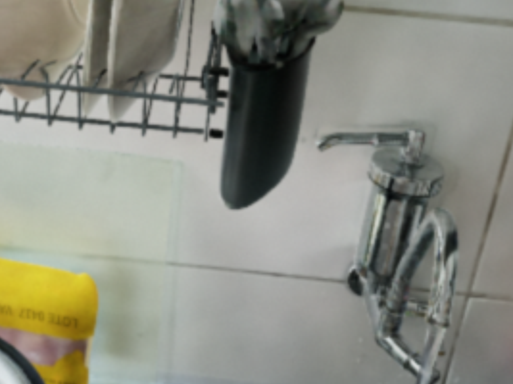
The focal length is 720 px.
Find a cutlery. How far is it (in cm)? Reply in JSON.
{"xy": [237, 37], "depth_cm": 47.8}
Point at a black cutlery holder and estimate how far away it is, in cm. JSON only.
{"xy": [271, 118], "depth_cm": 51.4}
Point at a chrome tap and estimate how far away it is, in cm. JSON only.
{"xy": [383, 252], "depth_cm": 74.9}
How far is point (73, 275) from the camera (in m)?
0.80
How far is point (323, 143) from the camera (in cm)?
70.2
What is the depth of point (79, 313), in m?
0.79
